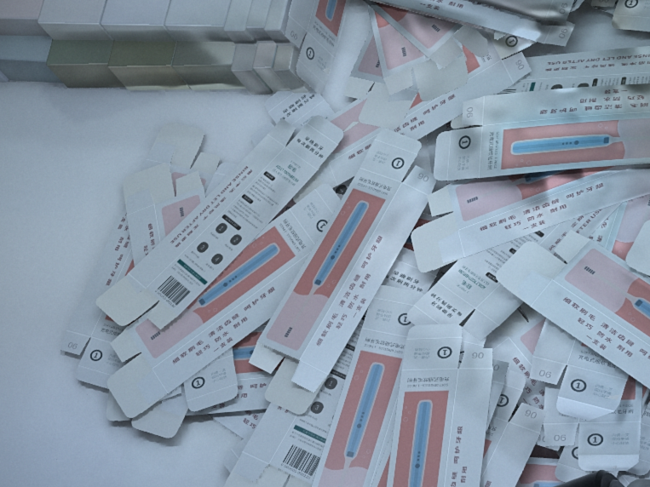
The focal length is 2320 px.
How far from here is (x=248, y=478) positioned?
1.854m

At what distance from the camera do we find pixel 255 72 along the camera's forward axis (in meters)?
2.010

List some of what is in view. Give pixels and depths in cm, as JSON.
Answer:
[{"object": "flat carton", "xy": [345, 253], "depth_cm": 190.2}]

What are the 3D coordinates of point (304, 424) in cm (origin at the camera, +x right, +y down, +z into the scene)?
(-1.6, 14.5, 185.8)

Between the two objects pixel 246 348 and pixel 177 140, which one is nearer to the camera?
pixel 246 348

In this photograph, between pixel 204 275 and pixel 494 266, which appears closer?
pixel 494 266

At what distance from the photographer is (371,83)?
6.526ft

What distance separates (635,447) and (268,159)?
17.64 inches

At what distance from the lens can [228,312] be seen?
193.0cm

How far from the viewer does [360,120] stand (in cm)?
197.5

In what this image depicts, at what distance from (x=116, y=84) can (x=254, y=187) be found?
203 millimetres

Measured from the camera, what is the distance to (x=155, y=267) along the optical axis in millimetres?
1975

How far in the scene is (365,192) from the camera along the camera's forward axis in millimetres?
1921

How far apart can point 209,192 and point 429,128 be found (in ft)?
0.673

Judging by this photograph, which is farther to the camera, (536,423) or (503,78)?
(503,78)

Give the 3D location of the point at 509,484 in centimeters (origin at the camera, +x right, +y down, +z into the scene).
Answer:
(13.8, 18.0, 173.6)

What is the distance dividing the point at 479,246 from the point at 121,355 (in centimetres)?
32.3

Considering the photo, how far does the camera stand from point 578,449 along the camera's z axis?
173.0cm
